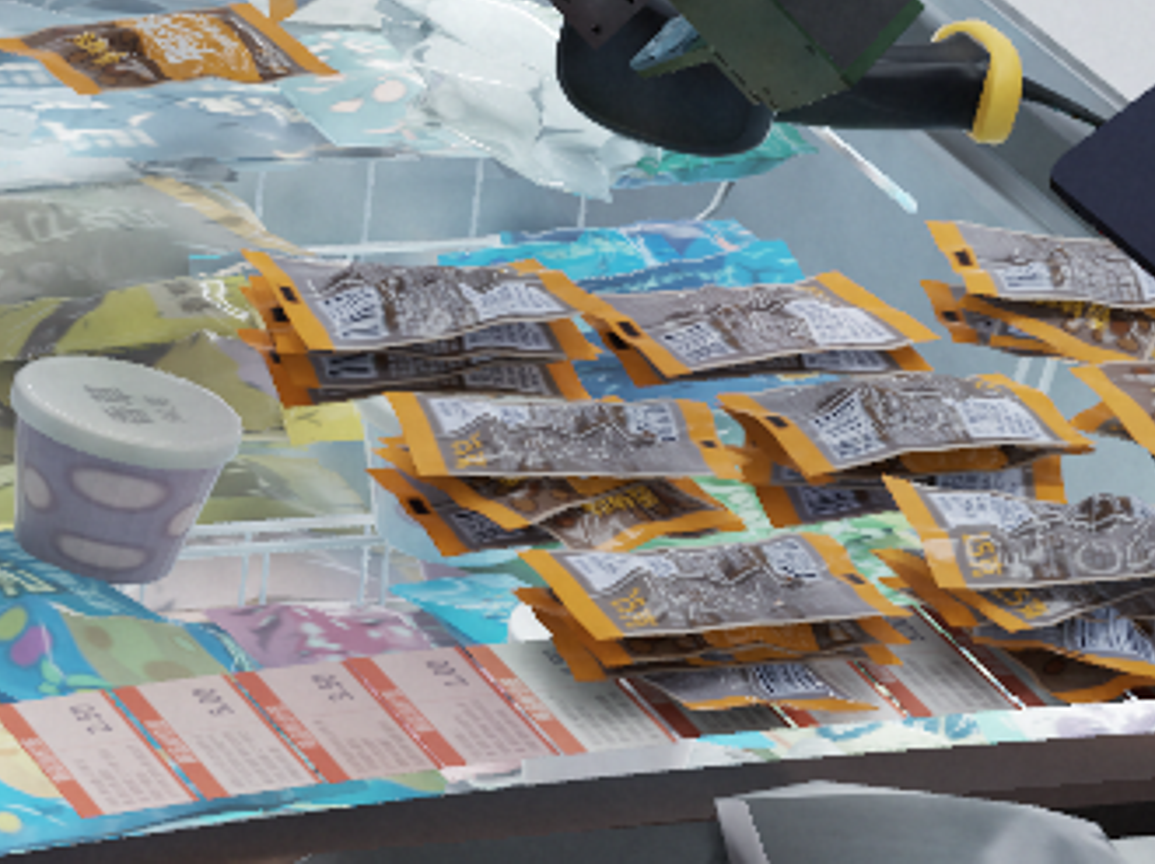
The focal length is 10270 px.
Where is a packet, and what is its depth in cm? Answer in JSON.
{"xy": [474, 442], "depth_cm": 356.7}
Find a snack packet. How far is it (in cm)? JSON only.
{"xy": [162, 43], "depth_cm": 398.1}
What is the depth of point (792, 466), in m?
3.602
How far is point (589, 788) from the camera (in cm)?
335.0
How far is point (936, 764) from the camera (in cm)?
339.6
